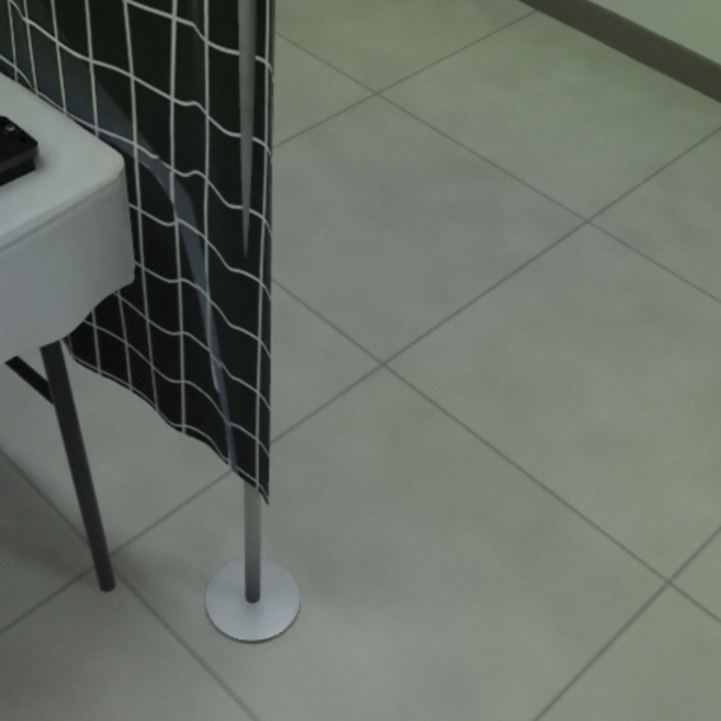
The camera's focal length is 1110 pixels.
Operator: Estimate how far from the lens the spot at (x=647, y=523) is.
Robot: Roughly 1.8 m from the viewpoint.
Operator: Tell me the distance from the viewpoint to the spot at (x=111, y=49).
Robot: Its depth is about 1.1 m.
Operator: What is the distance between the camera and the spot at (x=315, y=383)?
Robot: 1.9 m, roughly.
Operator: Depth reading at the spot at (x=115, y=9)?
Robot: Estimated at 1.0 m.
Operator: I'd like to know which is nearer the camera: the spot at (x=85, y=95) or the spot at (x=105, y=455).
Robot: It looks like the spot at (x=85, y=95) is nearer.
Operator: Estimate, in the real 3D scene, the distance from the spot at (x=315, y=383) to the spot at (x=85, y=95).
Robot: My estimate is 0.9 m.
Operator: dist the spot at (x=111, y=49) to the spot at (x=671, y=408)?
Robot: Just about 1.2 m.
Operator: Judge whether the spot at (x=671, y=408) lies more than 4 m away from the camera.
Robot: nope
